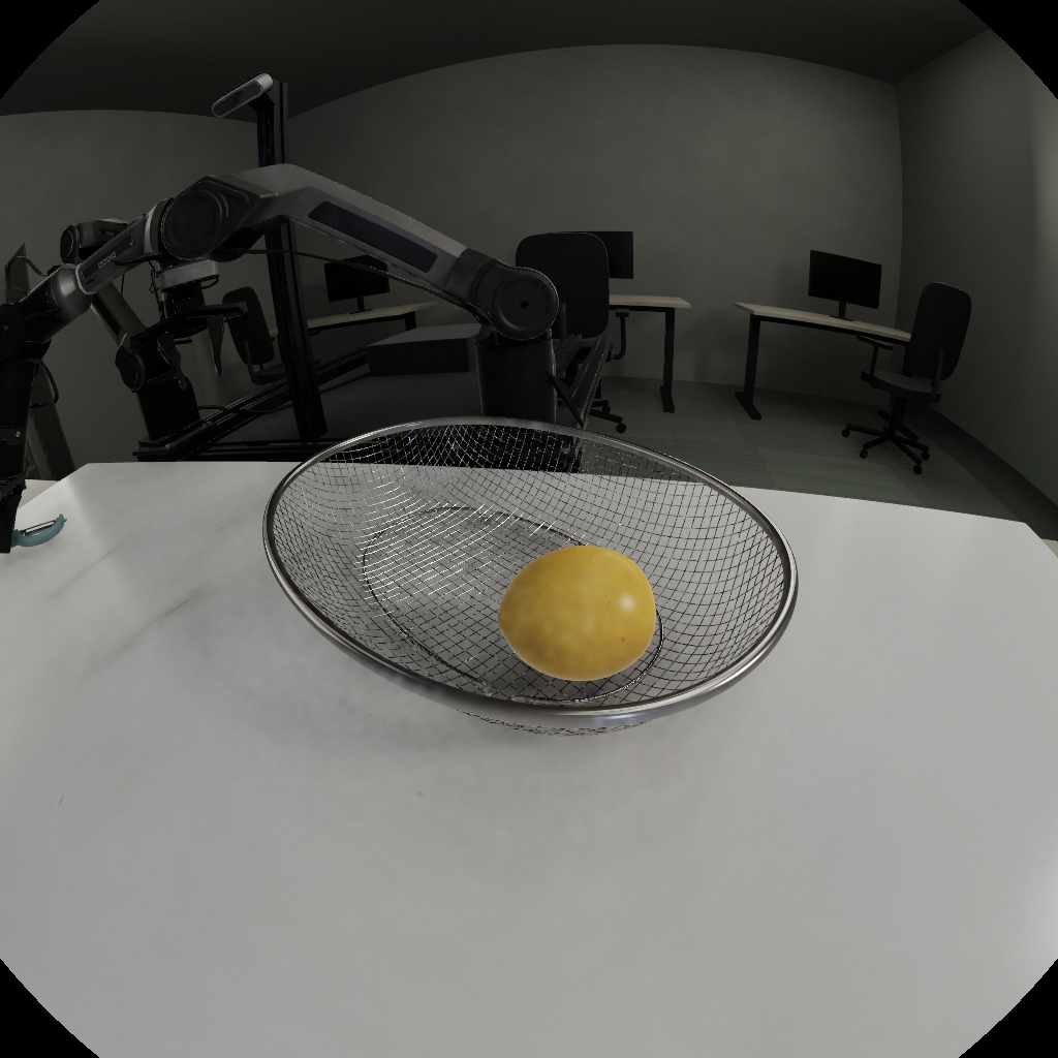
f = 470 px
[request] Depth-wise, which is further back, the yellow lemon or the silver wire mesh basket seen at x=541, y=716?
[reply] the yellow lemon
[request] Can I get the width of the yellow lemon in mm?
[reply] 63mm
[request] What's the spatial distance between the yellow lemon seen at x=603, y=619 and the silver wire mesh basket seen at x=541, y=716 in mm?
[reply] 57mm
